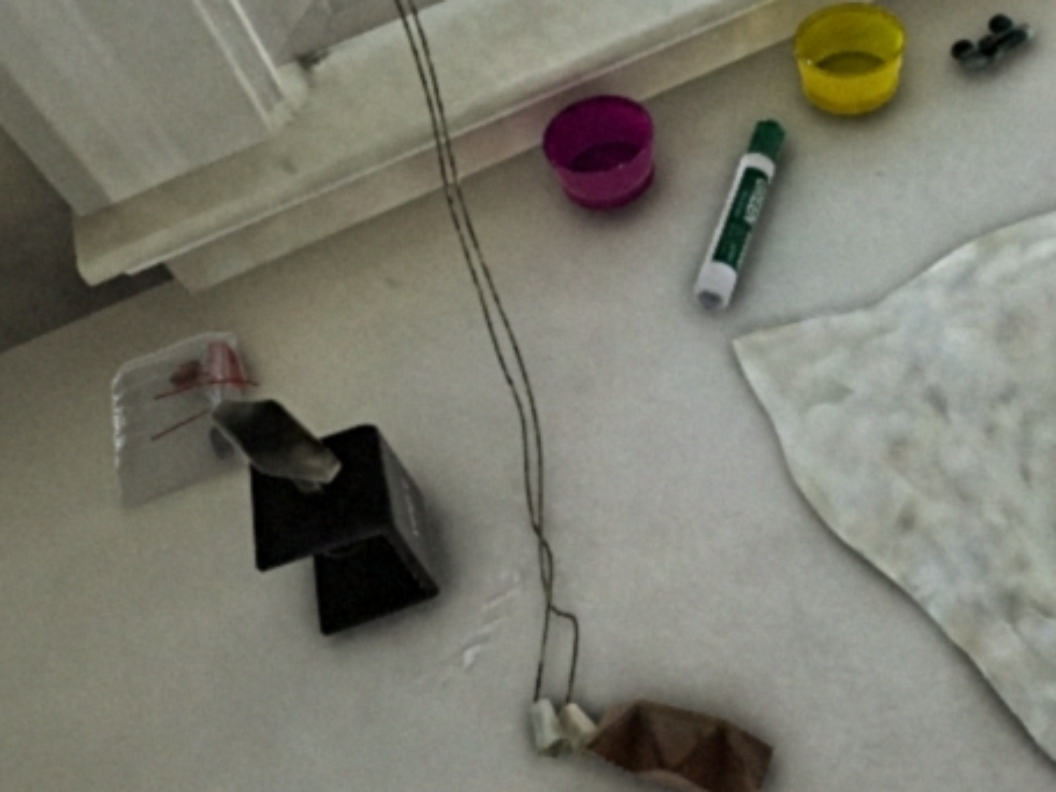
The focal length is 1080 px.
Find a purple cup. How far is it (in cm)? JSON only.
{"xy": [604, 161], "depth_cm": 60.0}
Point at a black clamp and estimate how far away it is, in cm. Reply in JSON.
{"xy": [319, 516], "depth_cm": 41.0}
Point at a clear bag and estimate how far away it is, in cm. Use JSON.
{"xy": [152, 421], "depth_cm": 51.4}
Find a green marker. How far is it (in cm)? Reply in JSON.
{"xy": [757, 175], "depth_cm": 55.8}
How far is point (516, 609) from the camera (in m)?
0.449
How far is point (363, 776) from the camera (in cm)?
41.6
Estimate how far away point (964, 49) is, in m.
0.597
